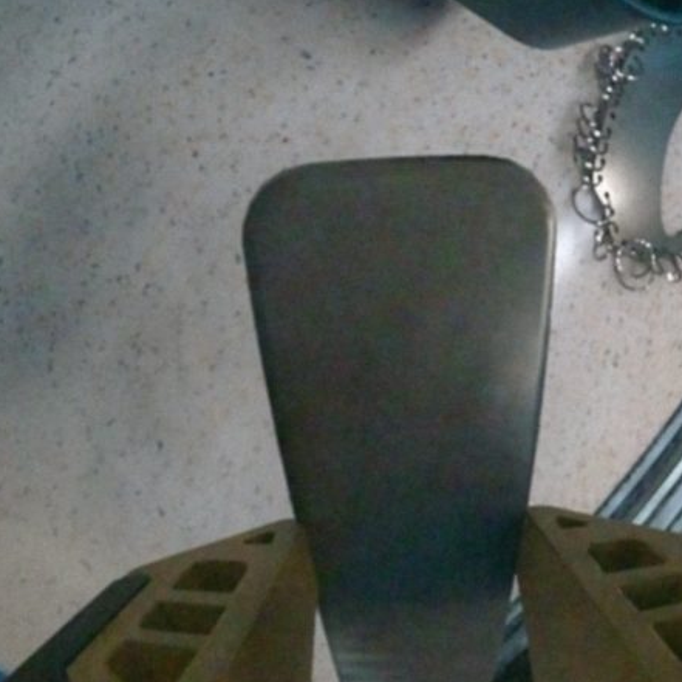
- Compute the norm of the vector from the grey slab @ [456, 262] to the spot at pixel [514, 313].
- Around 0.4 in, point to point.
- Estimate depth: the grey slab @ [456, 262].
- Estimated at 2.5 in.
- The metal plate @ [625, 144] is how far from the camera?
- About 8.5 in from the camera.
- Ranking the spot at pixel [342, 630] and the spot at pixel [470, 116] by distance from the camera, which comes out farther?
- The spot at pixel [470, 116] is farther.
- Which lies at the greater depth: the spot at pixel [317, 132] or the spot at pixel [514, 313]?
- That's the spot at pixel [317, 132].
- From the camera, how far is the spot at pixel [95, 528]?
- Maybe 8.4 in.
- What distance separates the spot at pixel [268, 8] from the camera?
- Depth: 7.2 in.
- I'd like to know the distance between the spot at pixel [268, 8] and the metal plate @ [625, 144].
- Close to 7.5 in.
